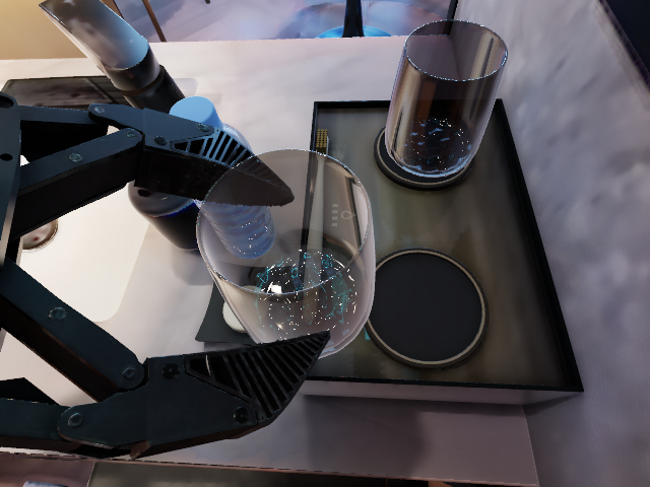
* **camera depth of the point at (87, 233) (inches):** 21.6
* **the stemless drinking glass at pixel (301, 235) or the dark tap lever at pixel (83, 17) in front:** stemless drinking glass
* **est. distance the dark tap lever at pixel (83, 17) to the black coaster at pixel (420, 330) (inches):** 14.4
